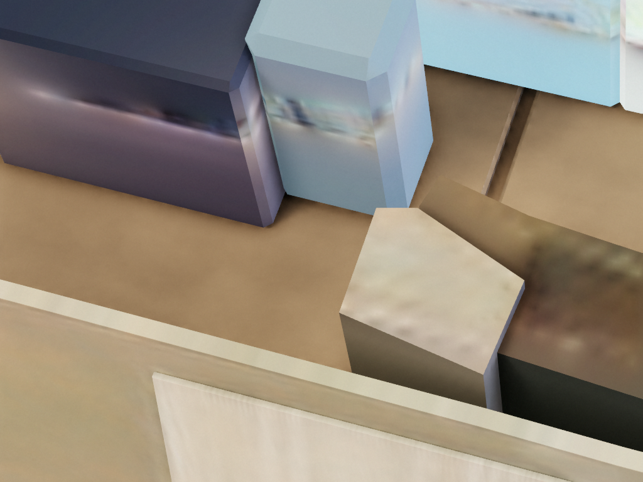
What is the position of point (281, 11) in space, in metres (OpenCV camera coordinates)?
(-0.010, -0.055, 0.580)

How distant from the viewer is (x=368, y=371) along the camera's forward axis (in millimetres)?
573

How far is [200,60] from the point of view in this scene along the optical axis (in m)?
0.581

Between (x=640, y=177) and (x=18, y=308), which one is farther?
(x=640, y=177)

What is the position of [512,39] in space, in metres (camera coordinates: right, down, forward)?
(0.050, -0.053, 0.630)

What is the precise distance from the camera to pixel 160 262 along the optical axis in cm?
63.6

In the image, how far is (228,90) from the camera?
1.897 ft

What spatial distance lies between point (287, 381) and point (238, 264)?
0.096m

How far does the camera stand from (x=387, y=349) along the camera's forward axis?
0.556m

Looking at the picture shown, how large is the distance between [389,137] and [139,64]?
0.212ft

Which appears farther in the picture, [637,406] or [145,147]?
[145,147]

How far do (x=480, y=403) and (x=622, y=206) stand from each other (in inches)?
3.80

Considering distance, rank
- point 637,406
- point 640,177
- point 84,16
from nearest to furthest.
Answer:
1. point 637,406
2. point 84,16
3. point 640,177

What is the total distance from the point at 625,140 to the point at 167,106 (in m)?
0.127

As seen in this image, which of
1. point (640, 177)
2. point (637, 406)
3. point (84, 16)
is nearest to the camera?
point (637, 406)

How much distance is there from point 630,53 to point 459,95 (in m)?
0.054

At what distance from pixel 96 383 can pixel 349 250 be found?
9.0 centimetres

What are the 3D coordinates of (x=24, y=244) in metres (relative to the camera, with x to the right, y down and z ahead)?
(-0.079, 0.001, 0.643)

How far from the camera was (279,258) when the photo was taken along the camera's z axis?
0.632m

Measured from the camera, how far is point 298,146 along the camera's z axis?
0.612 meters

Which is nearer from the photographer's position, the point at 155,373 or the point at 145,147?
the point at 155,373

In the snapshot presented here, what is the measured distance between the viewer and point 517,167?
63.8 cm

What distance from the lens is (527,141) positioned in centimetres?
64.2
